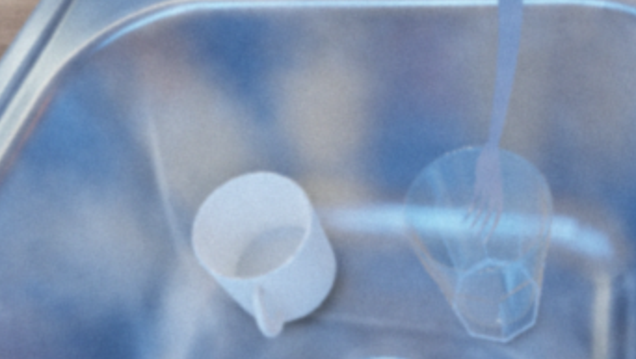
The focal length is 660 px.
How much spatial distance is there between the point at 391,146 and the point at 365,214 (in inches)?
2.83

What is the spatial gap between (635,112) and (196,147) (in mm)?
296

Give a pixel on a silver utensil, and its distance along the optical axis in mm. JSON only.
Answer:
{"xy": [510, 13], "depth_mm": 258}

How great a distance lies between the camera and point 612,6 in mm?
322

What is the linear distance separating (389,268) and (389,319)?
39 mm

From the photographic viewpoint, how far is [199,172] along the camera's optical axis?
1.653ft

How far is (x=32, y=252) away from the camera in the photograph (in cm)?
38.6

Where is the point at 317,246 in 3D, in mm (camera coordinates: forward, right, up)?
(441, 0, -45)

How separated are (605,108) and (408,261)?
0.605ft

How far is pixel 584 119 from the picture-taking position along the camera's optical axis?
1.269 ft

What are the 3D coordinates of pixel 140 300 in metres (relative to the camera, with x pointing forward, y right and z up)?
(0.465, -0.120, -0.083)

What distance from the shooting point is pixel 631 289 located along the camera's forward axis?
40.9 cm

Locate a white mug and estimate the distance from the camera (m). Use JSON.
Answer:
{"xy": [244, 252], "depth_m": 0.513}

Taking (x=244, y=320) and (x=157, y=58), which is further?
(x=244, y=320)

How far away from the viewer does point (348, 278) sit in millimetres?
496

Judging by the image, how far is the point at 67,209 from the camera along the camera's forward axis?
40.9 centimetres

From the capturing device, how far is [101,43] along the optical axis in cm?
41.5
